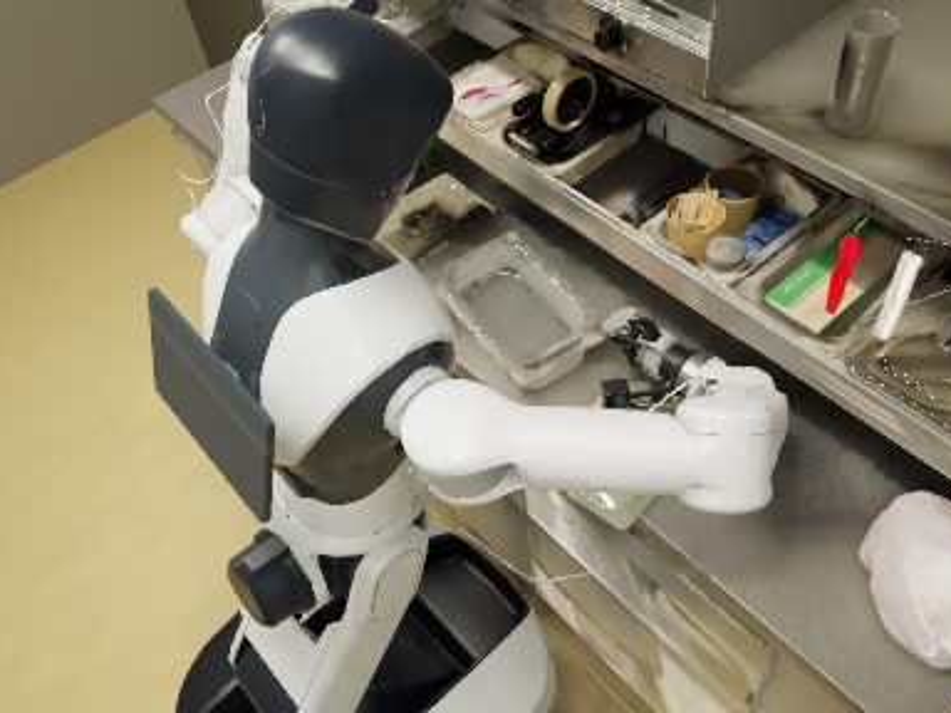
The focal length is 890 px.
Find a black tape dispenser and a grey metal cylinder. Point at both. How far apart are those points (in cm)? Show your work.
Black tape dispenser: pixel (570, 122), depth: about 144.2 cm
Grey metal cylinder: pixel (860, 85), depth: about 92.1 cm
Offset in the image plane: about 26.0 cm
Depth offset = 144.2 - 92.1 = 52.1 cm
Straight-line distance = sqrt(offset in the image plane^2 + depth offset^2) = sqrt(26.0^2 + 52.1^2) = 58.2 cm
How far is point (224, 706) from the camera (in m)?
1.749
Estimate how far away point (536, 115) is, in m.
1.477
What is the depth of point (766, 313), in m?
1.180
